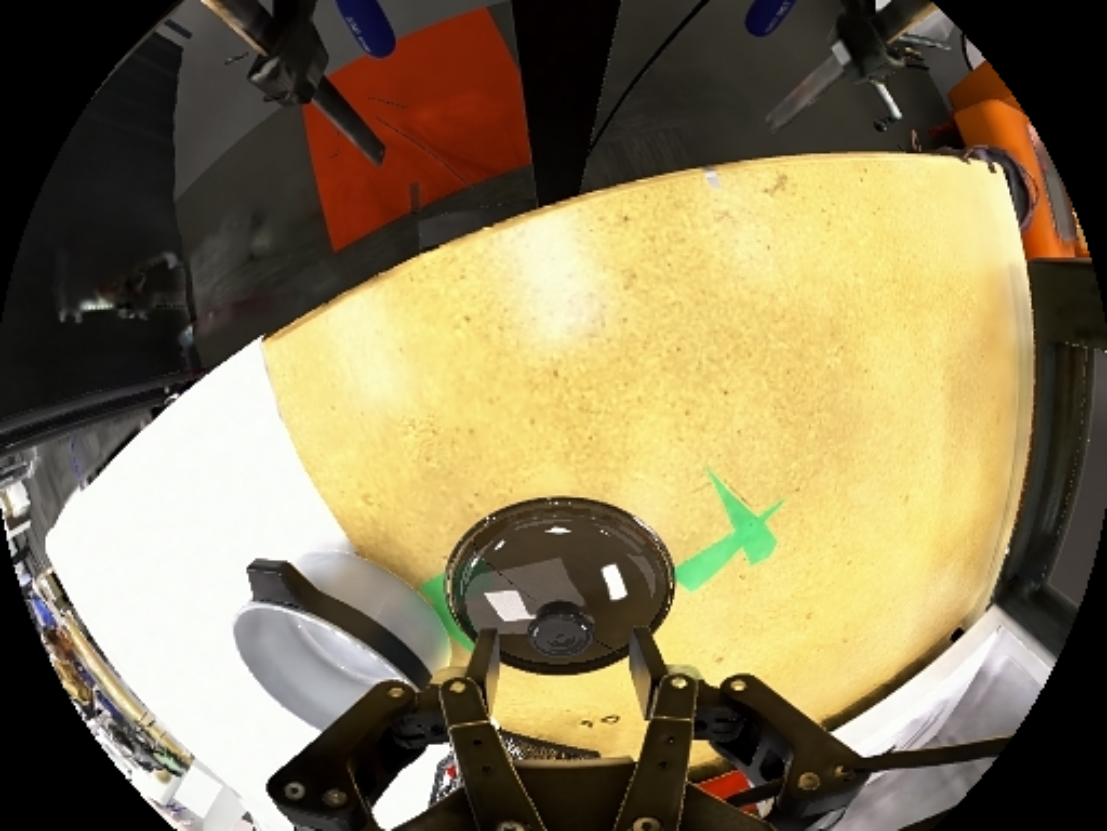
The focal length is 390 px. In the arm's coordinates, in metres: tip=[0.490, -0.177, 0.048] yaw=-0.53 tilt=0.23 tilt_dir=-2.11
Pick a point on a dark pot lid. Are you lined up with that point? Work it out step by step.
Dark pot lid: pixel (550, 570)
Going straight down, the gripper lands at: (563, 619)
Error right in the picture ≈ -0.006 m
Error up in the picture ≈ 0.018 m
Picture right, in the arm's axes = (cos(yaw), sin(yaw)) = (cos(-0.53), sin(-0.53)) = (0.863, -0.506)
Picture up, in the arm's axes = (-sin(yaw), cos(yaw)) = (0.506, 0.863)
Move = error right × picture right + error up × picture up = -0.006 × (0.863, -0.506) + 0.018 × (0.506, 0.863) = (0.004, 0.019) m
Goal = tip + move = (0.490, -0.177) + (0.004, 0.019) = (0.494, -0.158) m
Distance to move = √(0.004² + 0.019²) = 0.019 m
Lined up (within 0.02 m)? 0.019 < 0.02, so yes
